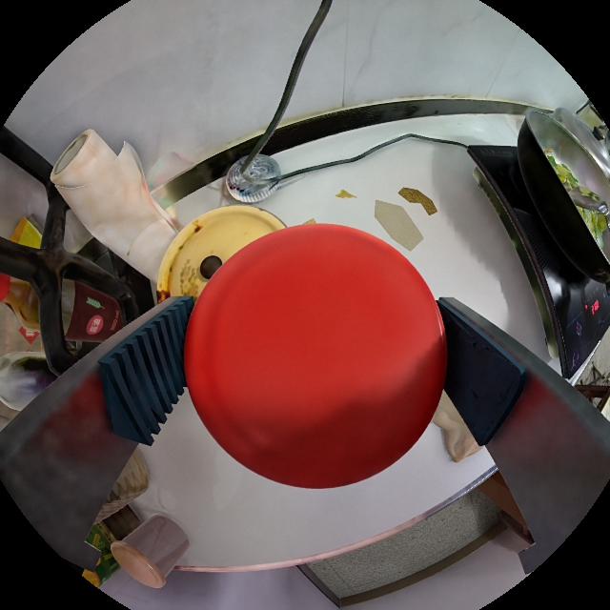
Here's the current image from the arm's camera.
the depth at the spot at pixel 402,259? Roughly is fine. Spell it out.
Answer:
six centimetres
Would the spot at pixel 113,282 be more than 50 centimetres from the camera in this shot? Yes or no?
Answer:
no
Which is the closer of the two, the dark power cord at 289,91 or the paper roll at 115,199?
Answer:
the dark power cord
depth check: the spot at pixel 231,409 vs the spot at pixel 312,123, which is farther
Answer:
the spot at pixel 312,123
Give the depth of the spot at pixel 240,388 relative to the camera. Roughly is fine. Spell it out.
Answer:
five centimetres
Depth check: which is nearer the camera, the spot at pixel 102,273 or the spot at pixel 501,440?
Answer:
the spot at pixel 501,440
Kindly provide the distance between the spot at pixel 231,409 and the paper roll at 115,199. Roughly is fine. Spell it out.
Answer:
twenty-eight centimetres
